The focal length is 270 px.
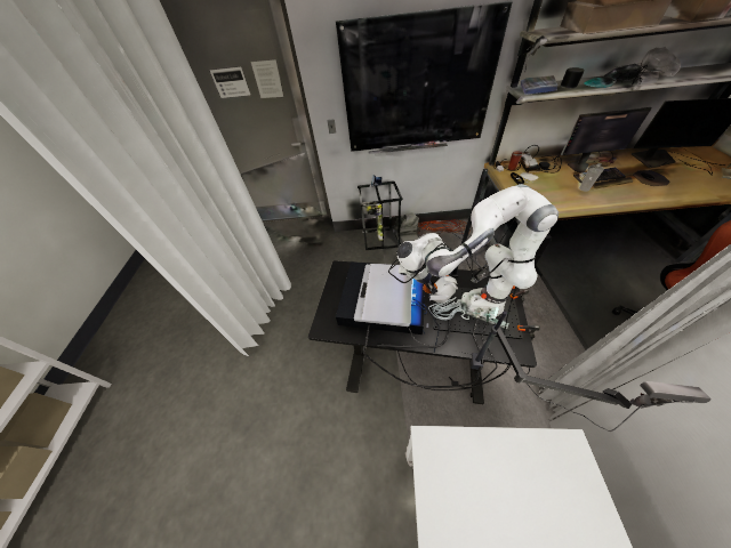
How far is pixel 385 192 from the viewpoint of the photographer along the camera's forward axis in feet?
9.793

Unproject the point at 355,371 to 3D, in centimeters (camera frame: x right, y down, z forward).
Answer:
(-7.5, 75.9, 211.0)

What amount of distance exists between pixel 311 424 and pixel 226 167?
6.127 feet

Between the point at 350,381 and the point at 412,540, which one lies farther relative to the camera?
the point at 350,381

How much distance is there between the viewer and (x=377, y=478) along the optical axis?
1.748 m

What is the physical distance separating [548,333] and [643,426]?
3.703 ft

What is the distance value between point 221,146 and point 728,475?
106.14 inches

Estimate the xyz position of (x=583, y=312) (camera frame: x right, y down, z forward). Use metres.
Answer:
(1.916, 0.337, 2.391)

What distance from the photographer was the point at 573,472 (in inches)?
44.12

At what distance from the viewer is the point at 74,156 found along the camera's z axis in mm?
1070

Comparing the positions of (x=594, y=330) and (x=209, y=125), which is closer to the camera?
(x=209, y=125)

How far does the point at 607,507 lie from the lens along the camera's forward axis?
1.045 meters

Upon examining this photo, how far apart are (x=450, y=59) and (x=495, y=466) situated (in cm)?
264.1

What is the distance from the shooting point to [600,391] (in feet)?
4.663

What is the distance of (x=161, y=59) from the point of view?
132.2cm

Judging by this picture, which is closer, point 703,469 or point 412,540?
point 703,469

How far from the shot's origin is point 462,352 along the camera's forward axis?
140.9 cm

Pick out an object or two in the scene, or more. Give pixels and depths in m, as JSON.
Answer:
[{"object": "wide carton", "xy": [591, 23], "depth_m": 1.687}, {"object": "black flat box", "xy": [348, 301], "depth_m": 1.559}]
